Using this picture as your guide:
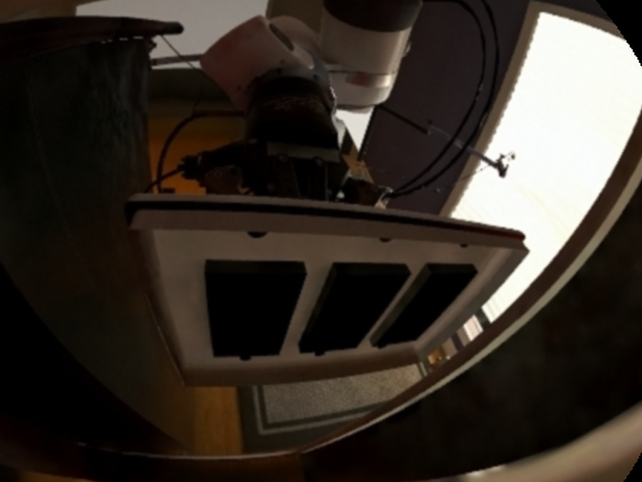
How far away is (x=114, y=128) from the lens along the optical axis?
24.3 centimetres

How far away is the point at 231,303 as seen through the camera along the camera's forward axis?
0.10 meters

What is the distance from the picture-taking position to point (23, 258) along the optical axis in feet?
0.35

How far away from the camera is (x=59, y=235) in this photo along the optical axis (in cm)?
15.5

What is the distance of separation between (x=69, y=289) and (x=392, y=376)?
149.0 cm

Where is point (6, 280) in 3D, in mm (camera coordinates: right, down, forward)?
(-205, 21, 91)

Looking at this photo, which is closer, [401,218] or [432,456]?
[401,218]

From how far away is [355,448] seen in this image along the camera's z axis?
52.0 cm

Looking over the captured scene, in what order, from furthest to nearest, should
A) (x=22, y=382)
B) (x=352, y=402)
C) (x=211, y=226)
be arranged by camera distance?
(x=352, y=402), (x=22, y=382), (x=211, y=226)

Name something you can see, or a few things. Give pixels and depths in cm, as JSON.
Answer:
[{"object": "switch plate", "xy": [264, 287], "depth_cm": 9.4}]

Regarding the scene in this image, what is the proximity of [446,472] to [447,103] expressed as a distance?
6.246 ft

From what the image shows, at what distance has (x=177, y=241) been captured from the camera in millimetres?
79

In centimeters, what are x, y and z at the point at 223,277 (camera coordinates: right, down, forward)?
(-3.2, 1.2, 8.6)

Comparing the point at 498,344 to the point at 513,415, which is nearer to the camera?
the point at 513,415

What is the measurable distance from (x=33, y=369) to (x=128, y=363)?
0.498 feet

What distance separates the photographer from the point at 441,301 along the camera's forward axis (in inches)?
5.36

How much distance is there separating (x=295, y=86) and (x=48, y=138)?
20.1 centimetres

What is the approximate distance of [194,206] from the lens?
0.07 m
